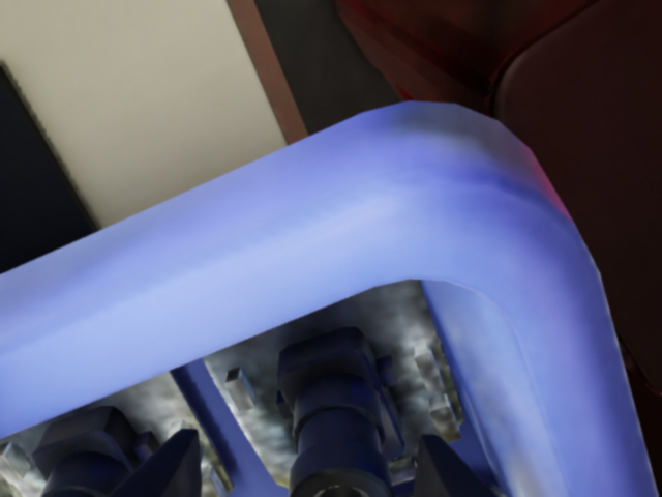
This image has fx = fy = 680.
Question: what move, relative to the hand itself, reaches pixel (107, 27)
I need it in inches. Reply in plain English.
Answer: The fingertips will meet pixel (107, 27) after a gripper-frame move of 1.3 inches to the left, 2.5 inches up and 1.2 inches forward.

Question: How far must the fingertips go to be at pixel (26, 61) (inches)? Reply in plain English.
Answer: The straight-line distance between the gripper tips and pixel (26, 61) is 3.2 inches.

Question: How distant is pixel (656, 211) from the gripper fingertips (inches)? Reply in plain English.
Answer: Right now, pixel (656, 211) is 14.3 inches from the gripper tips.

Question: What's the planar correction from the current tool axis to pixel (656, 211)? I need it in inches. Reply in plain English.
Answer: Aligning the claw with pixel (656, 211) in the gripper's own frame takes 8.0 inches to the right and 3.1 inches down.

